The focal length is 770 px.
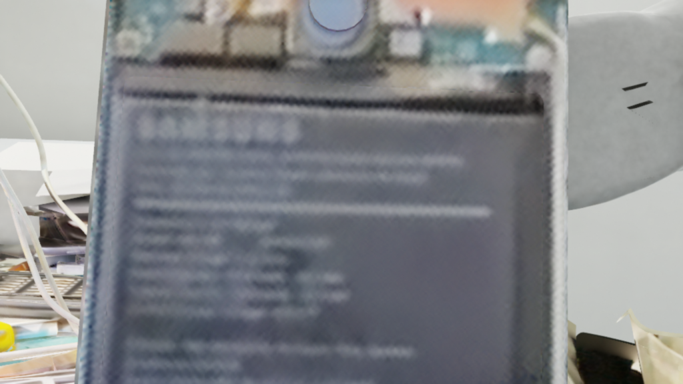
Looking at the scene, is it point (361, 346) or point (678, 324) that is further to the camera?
point (678, 324)

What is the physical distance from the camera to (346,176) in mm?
115

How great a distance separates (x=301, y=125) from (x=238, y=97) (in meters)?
0.01

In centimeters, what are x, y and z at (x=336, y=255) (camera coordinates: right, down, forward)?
(-0.1, 0.9, 11.4)

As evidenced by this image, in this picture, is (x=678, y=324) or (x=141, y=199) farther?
(x=678, y=324)

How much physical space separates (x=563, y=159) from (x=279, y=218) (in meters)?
0.04

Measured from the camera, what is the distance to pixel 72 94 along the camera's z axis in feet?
4.78

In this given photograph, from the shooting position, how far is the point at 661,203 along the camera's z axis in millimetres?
1613

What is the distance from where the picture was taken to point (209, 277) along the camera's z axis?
0.11 metres

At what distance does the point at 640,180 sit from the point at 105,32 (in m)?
0.30

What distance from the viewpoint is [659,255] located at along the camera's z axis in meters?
1.64

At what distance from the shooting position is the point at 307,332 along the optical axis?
0.11 m

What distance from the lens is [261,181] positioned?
0.12 metres

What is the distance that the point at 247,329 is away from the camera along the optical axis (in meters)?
0.11

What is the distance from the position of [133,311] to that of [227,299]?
0.01m

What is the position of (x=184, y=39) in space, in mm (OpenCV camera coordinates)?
(-24, -23, 118)
